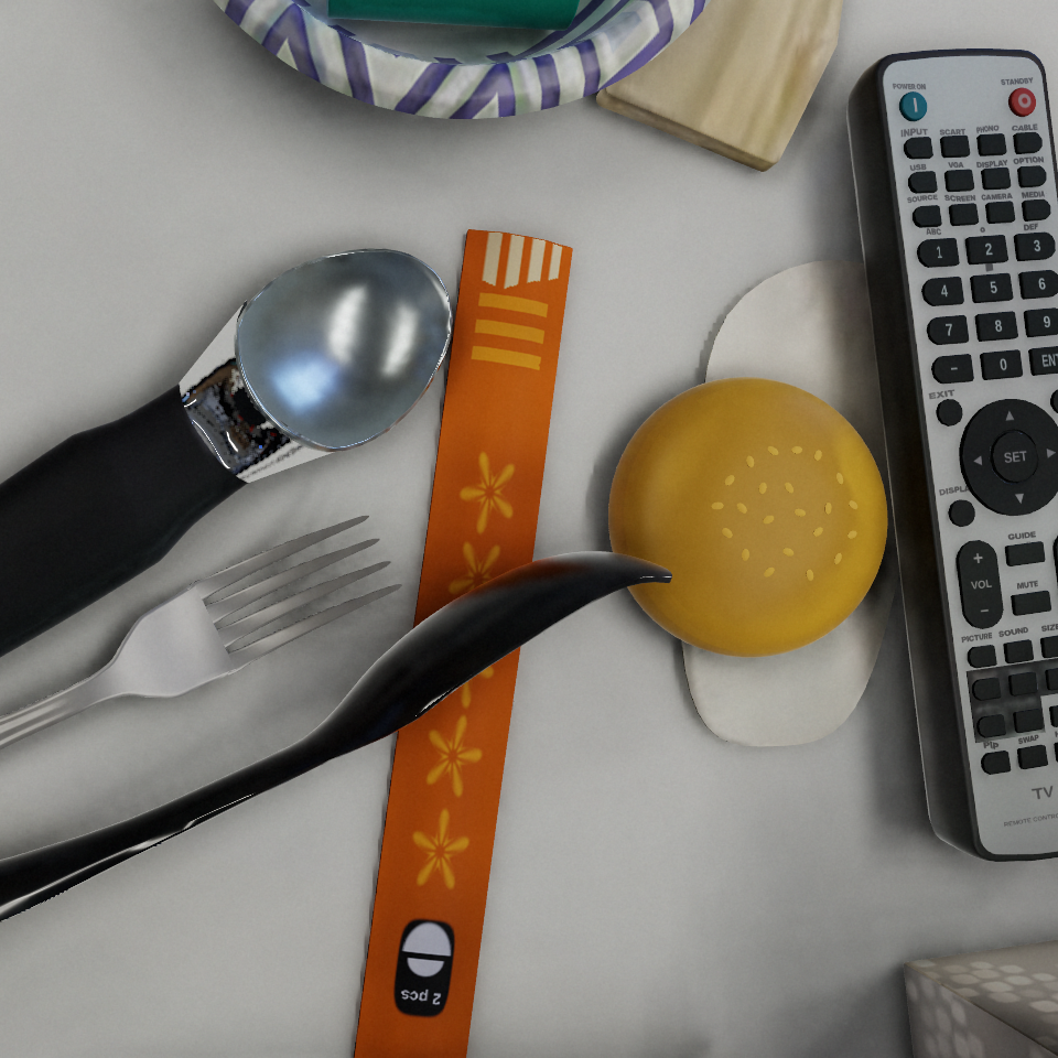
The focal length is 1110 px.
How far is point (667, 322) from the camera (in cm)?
29.3
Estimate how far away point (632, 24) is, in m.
0.256
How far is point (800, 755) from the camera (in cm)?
29.4
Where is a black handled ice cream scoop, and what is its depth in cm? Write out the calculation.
Location: (285, 364)
Opposite edges: (66, 438), (158, 561)
Apparent span = √((158 - 66)² + (561 - 438)²) = 154 px
Physical span ≈ 3.5 cm
Depth = focal length × physical span / apparent span = 1110 × 3.5 / 154 = 25.2 cm
